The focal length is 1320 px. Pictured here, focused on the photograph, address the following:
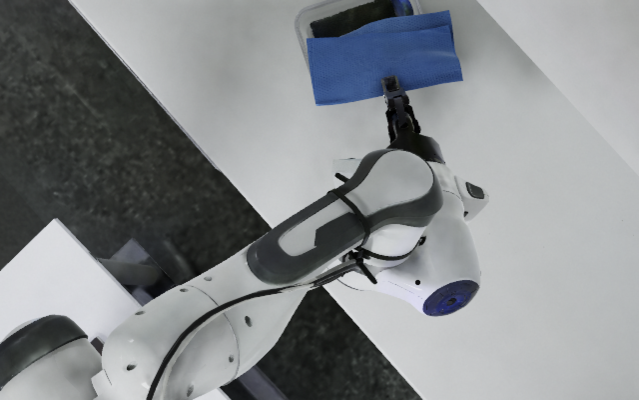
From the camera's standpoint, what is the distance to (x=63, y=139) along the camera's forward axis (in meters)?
2.755

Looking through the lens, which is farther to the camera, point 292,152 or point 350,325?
point 350,325

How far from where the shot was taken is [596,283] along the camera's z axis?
1.808 meters

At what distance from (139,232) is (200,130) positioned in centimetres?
93.6

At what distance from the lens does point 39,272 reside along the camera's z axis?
6.525 feet

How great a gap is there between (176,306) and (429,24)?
0.658 meters

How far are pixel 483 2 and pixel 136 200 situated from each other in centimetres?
165.9

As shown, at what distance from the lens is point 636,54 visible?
0.917m

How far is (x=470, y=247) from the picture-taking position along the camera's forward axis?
1505 mm

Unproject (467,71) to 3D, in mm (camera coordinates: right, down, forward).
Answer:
(206, -178, 1832)

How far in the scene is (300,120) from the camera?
1836 mm

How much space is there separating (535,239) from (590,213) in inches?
3.28

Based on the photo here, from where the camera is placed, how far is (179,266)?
2.730m

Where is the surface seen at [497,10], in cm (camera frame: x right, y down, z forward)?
(15.6, -16.6, 115.7)

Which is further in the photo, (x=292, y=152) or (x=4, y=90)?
(x=4, y=90)

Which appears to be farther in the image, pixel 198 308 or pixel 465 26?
pixel 465 26

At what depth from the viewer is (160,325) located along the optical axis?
4.170ft
